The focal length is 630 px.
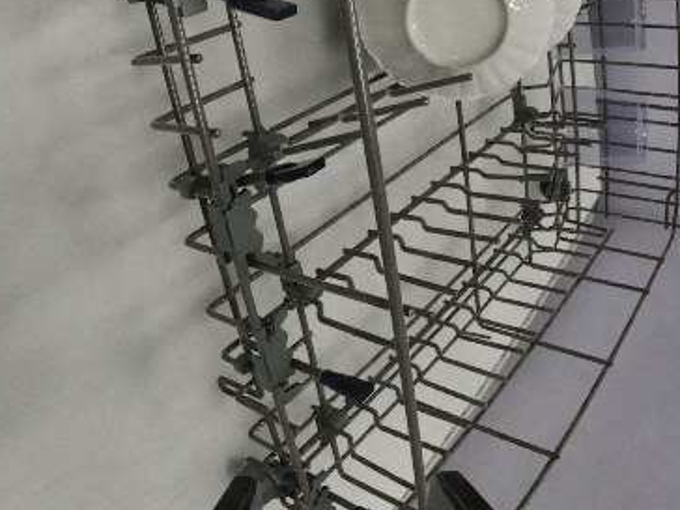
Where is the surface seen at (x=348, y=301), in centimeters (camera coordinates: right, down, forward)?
(0.6, 3.4, 46.3)

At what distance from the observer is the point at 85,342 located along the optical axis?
298 millimetres

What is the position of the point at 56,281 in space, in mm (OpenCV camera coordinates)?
(-134, 13, 279)

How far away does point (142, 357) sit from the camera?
0.33 meters

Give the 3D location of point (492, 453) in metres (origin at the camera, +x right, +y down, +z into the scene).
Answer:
(0.171, 0.222, 0.673)

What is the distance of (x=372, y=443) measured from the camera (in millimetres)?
537

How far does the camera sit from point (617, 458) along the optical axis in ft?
2.03

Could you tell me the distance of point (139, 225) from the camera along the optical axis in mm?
310

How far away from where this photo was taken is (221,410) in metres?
0.38

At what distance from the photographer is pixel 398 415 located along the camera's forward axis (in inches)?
22.12

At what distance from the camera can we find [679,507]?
0.55 meters

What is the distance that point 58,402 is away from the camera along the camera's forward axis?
29.2 centimetres
